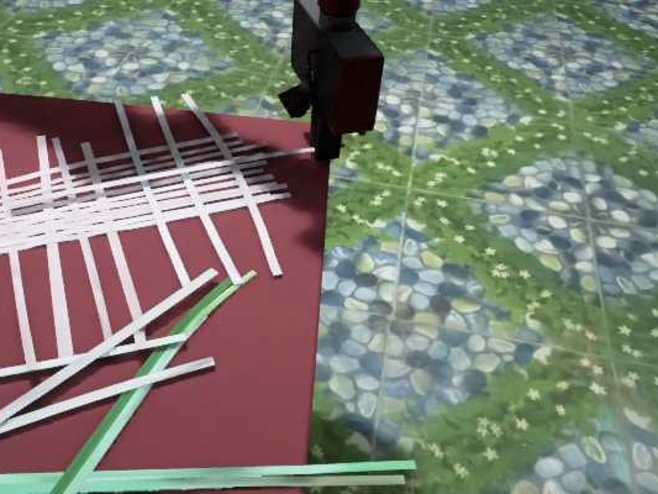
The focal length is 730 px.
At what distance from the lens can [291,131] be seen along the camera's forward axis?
2.873 ft

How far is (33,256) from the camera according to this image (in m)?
0.68

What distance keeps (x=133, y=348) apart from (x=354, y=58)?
332mm

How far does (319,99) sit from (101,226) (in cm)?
25.7

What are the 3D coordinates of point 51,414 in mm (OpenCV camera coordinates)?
(-213, 128, 550)

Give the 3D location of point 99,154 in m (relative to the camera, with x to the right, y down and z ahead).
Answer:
(-0.258, -0.103, 0.807)

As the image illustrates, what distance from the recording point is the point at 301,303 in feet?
2.19

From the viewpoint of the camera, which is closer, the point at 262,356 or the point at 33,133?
the point at 262,356

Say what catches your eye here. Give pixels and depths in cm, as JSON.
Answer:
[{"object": "straight white strip", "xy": [156, 211], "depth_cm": 73.7}]

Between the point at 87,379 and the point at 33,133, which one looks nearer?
the point at 87,379

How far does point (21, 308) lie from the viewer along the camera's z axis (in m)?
0.62

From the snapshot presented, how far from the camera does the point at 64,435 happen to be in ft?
1.79

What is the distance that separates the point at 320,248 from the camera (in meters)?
0.72

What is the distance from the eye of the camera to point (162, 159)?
80.8 cm

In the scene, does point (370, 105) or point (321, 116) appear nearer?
point (370, 105)

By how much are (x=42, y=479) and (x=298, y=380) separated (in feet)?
0.68

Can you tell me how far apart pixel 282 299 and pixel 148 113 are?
1.134 feet

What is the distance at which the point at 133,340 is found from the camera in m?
0.62
